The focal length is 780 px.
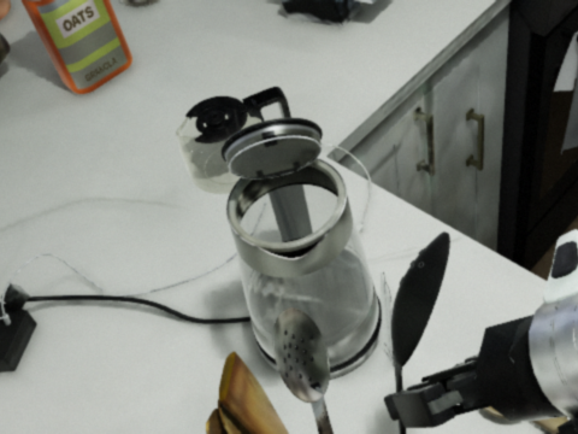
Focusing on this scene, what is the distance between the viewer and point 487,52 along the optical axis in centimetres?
140.5

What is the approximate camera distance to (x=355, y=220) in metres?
1.053

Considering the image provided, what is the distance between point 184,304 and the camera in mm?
1011

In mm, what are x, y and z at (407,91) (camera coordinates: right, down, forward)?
(185, -197, 1222)

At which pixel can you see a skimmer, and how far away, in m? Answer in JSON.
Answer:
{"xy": [288, 342], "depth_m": 0.661}

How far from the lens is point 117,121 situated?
1.270 metres

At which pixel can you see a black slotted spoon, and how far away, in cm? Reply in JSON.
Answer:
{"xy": [418, 283], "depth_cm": 65.0}

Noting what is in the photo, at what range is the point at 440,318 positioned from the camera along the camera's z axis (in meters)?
0.935

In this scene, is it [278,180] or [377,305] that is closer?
[278,180]

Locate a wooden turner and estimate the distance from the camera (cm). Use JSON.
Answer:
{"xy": [249, 412], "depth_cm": 60.9}

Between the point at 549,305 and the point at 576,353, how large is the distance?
0.047 meters

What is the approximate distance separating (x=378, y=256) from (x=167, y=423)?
337 mm

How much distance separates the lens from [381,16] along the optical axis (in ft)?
4.344

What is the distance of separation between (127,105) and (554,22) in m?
0.764

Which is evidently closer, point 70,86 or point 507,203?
point 70,86

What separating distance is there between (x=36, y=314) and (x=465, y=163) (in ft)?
2.955

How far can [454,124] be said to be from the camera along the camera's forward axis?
1443 millimetres

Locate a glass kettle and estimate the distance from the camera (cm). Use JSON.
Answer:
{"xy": [302, 264], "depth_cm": 74.4}

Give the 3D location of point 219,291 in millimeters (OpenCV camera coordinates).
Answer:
(-91, 97, 1015)

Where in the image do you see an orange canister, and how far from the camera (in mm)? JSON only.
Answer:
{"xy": [75, 34], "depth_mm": 1244}

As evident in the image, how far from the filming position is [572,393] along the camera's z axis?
1.631 feet

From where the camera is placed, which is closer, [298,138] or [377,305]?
[298,138]
